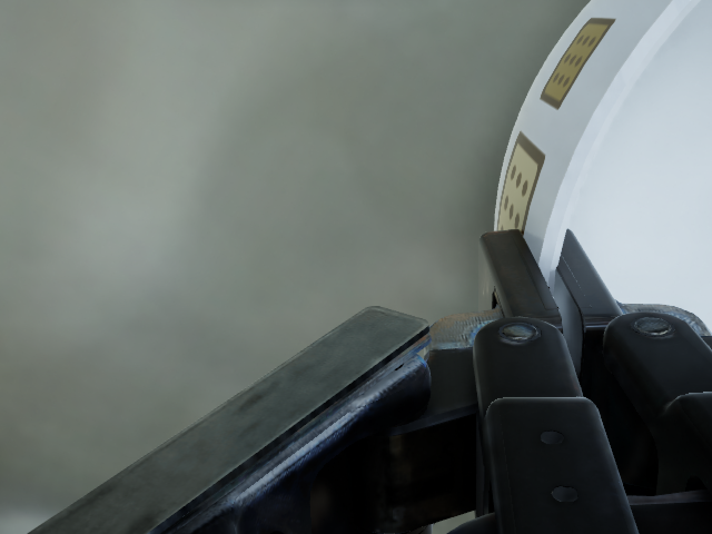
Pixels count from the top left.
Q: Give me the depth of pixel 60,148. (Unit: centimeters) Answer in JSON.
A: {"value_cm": 21.2}
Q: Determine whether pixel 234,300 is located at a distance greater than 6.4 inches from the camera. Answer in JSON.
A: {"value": true}
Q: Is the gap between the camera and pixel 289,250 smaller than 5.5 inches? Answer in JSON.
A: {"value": false}
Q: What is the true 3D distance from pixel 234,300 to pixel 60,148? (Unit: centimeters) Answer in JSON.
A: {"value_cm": 5.4}
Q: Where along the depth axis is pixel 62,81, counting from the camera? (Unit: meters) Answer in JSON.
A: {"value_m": 0.206}
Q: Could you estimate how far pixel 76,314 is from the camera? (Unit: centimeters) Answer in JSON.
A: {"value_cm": 22.7}
